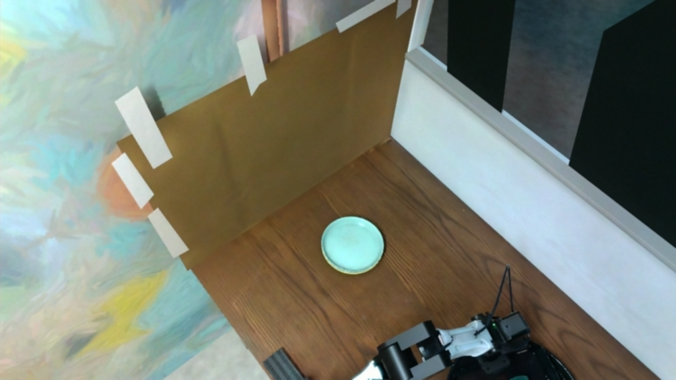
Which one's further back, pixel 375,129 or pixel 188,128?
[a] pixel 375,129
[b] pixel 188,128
a
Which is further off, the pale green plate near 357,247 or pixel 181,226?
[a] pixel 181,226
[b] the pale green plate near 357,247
b
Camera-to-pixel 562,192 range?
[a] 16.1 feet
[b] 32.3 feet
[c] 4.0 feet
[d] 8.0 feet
c
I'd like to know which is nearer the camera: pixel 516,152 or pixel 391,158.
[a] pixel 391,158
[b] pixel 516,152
b
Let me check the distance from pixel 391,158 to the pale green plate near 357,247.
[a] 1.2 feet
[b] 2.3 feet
a
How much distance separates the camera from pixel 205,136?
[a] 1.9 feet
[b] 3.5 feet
b
